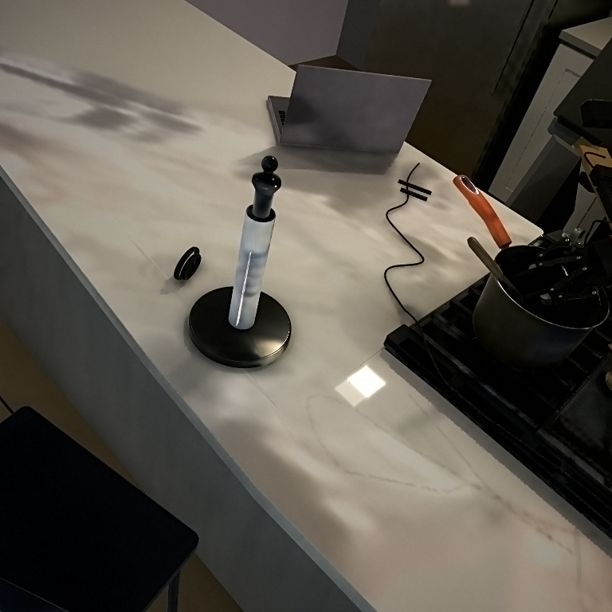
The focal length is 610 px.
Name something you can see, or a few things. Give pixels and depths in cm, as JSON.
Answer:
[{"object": "cooking utensil", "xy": [481, 253], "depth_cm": 92.4}, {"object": "open laptop", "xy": [342, 119], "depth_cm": 139.5}, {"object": "black stove grate", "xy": [531, 391], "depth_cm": 99.2}]

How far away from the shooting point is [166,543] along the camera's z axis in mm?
988

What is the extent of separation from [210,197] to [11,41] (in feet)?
2.452

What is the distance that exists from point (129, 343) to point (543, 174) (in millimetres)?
1714

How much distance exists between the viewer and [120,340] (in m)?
1.394

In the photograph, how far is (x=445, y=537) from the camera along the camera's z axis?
816 millimetres

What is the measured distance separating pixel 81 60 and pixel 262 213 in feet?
3.223

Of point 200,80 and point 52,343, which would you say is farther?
point 52,343

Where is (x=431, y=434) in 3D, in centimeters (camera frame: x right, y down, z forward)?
(19.0, 19.5, 93.0)

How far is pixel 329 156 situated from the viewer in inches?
56.60

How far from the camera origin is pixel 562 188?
2.190 metres

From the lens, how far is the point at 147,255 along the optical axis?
1.082m

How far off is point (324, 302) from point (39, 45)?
1.054 meters

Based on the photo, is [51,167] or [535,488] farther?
[51,167]

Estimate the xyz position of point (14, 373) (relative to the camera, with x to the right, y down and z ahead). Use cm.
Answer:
(-91.1, 21.1, 192.2)

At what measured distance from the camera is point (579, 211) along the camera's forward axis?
2735 mm

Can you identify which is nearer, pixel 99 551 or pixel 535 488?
pixel 535 488

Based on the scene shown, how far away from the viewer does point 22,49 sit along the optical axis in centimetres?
150.7
